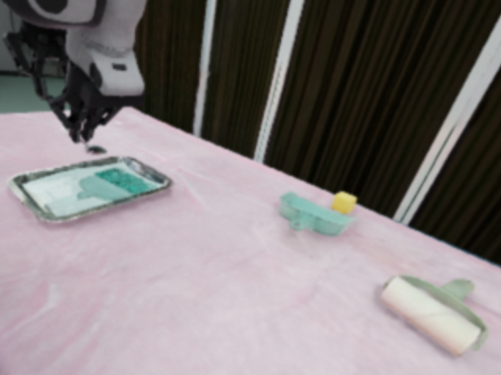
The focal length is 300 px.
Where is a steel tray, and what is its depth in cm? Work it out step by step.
Location: (13, 184)
Opposite edges: (20, 201), (164, 175)
Apparent size = sqrt((164 - 20)^2 + (201 - 175)^2) = 146 px
Physical size ≈ 26.0 cm
Distance from the camera = focal length * physical size / apparent size = 300 * 26.0 / 146 = 53.4 cm
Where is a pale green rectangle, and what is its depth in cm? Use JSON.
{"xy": [62, 198], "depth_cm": 49.7}
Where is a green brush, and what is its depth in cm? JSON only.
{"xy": [112, 179], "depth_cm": 59.1}
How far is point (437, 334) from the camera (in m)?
0.353
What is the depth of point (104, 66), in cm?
40.5
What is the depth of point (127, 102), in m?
0.459
